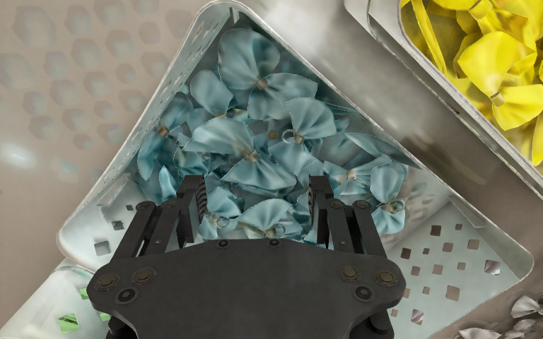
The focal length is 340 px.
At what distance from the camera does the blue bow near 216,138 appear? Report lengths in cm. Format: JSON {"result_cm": 17.2}
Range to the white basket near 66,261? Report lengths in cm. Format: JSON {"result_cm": 15.6}
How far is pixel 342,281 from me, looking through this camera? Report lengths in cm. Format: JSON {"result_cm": 9.5}
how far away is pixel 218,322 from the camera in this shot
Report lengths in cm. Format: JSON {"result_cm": 8.4}
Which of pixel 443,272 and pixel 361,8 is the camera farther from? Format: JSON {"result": "pixel 443,272"}
